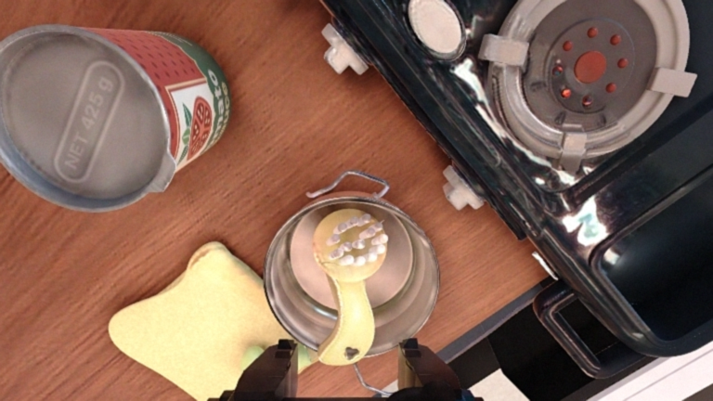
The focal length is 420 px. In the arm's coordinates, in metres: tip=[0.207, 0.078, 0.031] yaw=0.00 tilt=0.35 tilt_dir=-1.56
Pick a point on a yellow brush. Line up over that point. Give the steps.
Yellow brush: pixel (356, 231)
Going straight down, the gripper lands at: (349, 311)
Gap right in the image ≈ 0.003 m
Gap up in the image ≈ 0.041 m
Image right, in the arm's axes = (cos(yaw), sin(yaw)) = (cos(0.00), sin(0.00)) = (1.000, 0.000)
Image up, in the arm's axes = (-sin(yaw), cos(yaw)) = (0.000, 1.000)
Move = gap right · image right + gap up · image up = 0.003 · (1.000, 0.000) + 0.041 · (0.000, 1.000) = (0.003, 0.041) m
Target = tip + move = (0.207, 0.078) + (0.003, 0.041) = (0.210, 0.119) m
Length of the move = √(0.003² + 0.041²) = 0.041 m
Lined up already (within 0.02 m)? 0.041 ≥ 0.02, so no
